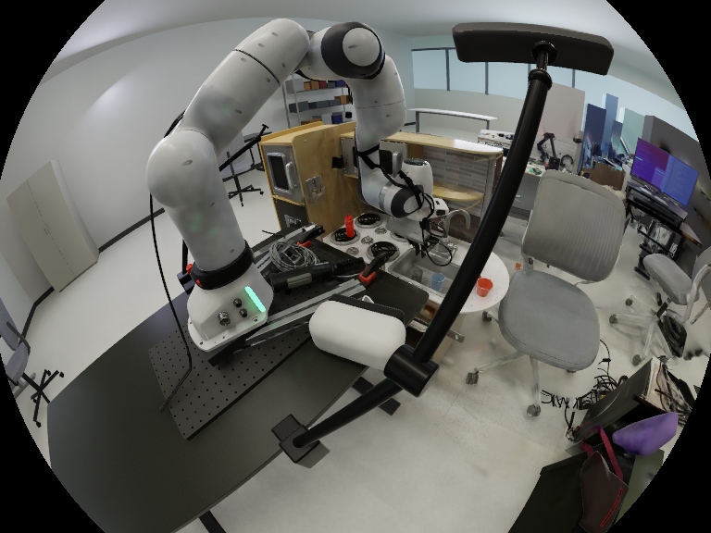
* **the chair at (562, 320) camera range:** 71.9 centimetres
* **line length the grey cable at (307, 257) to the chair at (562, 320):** 95.6 centimetres
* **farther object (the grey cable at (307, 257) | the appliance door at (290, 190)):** the appliance door
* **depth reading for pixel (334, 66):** 30.4 centimetres
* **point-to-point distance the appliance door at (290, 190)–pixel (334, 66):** 71.6 centimetres
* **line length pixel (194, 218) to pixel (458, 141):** 83.1 centimetres
